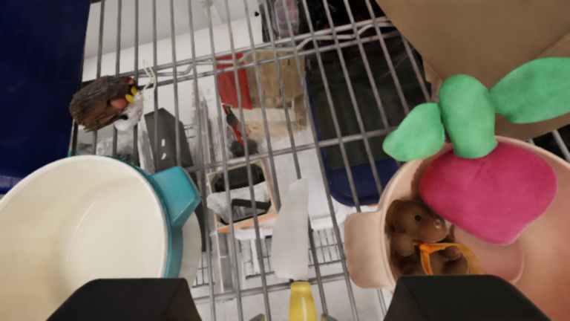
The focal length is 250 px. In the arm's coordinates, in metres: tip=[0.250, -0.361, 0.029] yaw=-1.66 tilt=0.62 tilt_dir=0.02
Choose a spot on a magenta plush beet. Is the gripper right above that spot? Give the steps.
Magenta plush beet: pixel (459, 180)
Where the gripper would land: (295, 308)
Error right in the picture ≈ 0.093 m
Error up in the picture ≈ 0.073 m
Picture right, in the arm's axes = (cos(yaw), sin(yaw)) = (cos(-1.66), sin(-1.66)) = (-0.089, -0.996)
Picture up, in the arm's axes = (-sin(yaw), cos(yaw)) = (0.996, -0.089)
Move = error right × picture right + error up × picture up = 0.093 × (-0.089, -0.996) + 0.073 × (0.996, -0.089) = (0.064, -0.099) m
Target = tip + move = (0.250, -0.361) + (0.064, -0.099) = (0.314, -0.460) m
Distance to move = √(0.064² + (-0.099)²) = 0.118 m
Lined up (within 0.02 m)? 0.118 ≥ 0.02, so no
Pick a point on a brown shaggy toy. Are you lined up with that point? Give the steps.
Brown shaggy toy: pixel (105, 100)
Where the gripper would land: (295, 308)
Error right in the picture ≈ -0.144 m
Error up in the picture ≈ 0.148 m
Picture right, in the arm's axes = (cos(yaw), sin(yaw)) = (cos(-1.66), sin(-1.66)) = (-0.089, -0.996)
Picture up, in the arm's axes = (-sin(yaw), cos(yaw)) = (0.996, -0.089)
Move = error right × picture right + error up × picture up = -0.144 × (-0.089, -0.996) + 0.148 × (0.996, -0.089) = (0.160, 0.130) m
Target = tip + move = (0.250, -0.361) + (0.160, 0.130) = (0.410, -0.231) m
Distance to move = √(0.160² + 0.130²) = 0.206 m
Lined up (within 0.02 m)? 0.206 ≥ 0.02, so no
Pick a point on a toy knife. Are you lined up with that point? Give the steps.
Toy knife: pixel (290, 218)
Where the gripper would land: (295, 308)
Error right in the picture ≈ -0.003 m
Error up in the picture ≈ 0.059 m
Picture right, in the arm's axes = (cos(yaw), sin(yaw)) = (cos(-1.66), sin(-1.66)) = (-0.089, -0.996)
Picture up, in the arm's axes = (-sin(yaw), cos(yaw)) = (0.996, -0.089)
Move = error right × picture right + error up × picture up = -0.003 × (-0.089, -0.996) + 0.059 × (0.996, -0.089) = (0.059, -0.002) m
Target = tip + move = (0.250, -0.361) + (0.059, -0.002) = (0.309, -0.363) m
Distance to move = √(0.059² + (-0.002)²) = 0.059 m
Lined up (within 0.02 m)? 0.059 ≥ 0.02, so no
